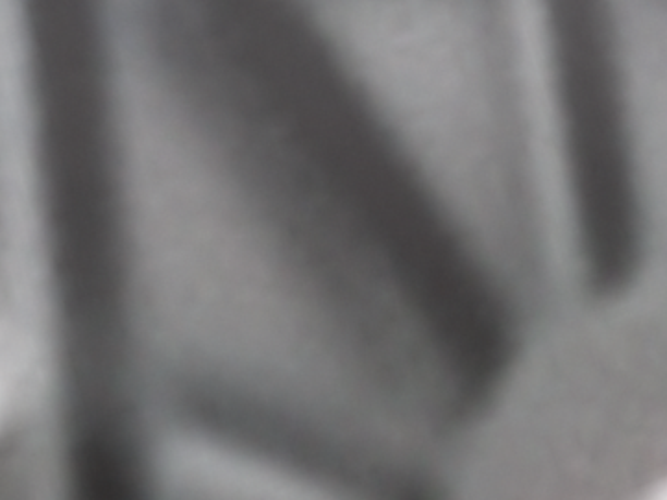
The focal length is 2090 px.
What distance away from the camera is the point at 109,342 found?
0.395ft

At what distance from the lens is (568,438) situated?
13.4 cm

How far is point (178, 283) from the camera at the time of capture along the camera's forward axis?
0.123 meters

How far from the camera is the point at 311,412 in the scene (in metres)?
0.126

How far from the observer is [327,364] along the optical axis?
0.127 meters

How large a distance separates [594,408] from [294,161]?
2.5cm

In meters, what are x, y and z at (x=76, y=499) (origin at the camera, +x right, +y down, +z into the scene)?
(-0.014, 0.014, 0.117)

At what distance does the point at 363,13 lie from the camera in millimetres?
133

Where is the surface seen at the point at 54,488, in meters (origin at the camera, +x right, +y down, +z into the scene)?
(-0.016, 0.013, 0.117)

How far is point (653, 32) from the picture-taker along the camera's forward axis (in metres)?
0.144

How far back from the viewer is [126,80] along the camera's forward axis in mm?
124

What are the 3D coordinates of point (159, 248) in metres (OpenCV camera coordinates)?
(-0.010, 0.000, 0.123)

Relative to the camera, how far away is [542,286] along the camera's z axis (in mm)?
135

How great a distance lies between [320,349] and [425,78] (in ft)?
0.065
